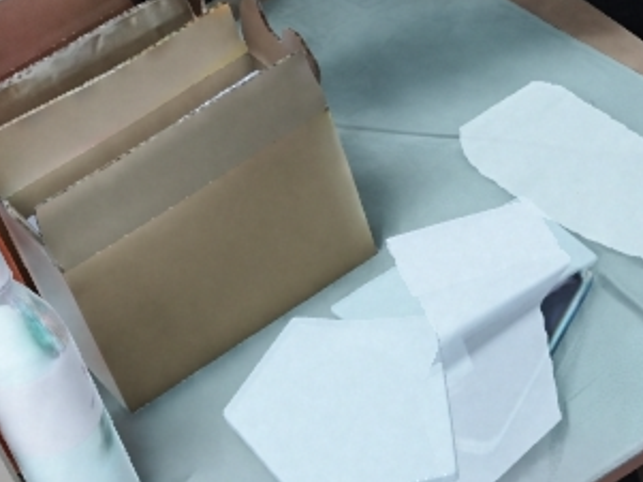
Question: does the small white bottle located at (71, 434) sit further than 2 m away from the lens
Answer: nope

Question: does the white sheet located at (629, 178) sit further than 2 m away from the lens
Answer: nope

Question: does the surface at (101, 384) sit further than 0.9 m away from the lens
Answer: yep

